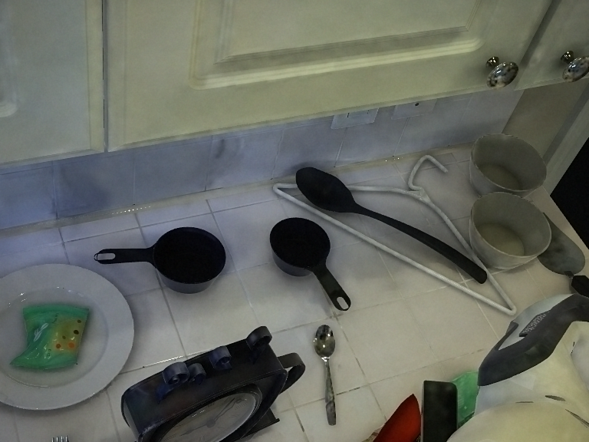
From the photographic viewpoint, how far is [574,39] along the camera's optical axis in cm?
71.6

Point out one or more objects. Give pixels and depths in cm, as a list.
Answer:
- green packet (41,352): 99.4 cm
- black boxy appliance (237,377): 83.5 cm
- black serving spoon (337,196): 125.9 cm
- white hanger (424,198): 129.1 cm
- black measuring cup (185,259): 114.2 cm
- metal spoon (325,345): 109.2 cm

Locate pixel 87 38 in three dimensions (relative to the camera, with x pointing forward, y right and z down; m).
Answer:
(0.519, -0.136, -0.120)

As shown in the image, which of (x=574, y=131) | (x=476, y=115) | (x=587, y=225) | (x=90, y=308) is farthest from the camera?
(x=587, y=225)

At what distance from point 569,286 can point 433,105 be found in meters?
0.356

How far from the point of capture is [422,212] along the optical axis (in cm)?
128.4

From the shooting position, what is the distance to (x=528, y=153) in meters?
1.344

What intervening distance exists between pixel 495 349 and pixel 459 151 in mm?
803

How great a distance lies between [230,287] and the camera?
3.704 ft

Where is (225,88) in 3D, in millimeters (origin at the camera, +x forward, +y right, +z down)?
(602, -53, -101)

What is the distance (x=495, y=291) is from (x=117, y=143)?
764 mm

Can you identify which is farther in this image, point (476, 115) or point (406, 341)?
point (476, 115)

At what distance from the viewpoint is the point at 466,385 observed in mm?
1078

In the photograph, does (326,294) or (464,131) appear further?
(464,131)

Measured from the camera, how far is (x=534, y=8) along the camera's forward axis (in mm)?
668

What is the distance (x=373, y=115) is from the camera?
1218mm

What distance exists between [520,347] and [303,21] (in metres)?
0.290

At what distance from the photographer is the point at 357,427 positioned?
1030 millimetres
